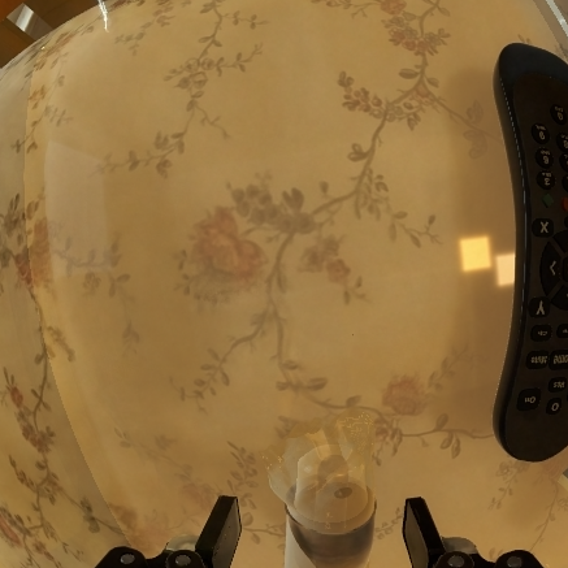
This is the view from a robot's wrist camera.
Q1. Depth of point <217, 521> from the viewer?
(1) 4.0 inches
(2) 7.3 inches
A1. (1) 4.0 inches

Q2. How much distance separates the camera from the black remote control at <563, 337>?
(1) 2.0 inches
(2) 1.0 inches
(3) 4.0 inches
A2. (3) 4.0 inches

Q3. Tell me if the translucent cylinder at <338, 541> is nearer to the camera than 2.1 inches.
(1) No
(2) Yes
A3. (1) No

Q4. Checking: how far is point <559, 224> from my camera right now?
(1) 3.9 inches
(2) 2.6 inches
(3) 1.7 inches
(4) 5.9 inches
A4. (1) 3.9 inches

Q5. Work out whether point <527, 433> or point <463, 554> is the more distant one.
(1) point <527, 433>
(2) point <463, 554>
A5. (1) point <527, 433>

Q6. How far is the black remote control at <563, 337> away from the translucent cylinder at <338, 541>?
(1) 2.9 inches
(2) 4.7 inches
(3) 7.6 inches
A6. (2) 4.7 inches

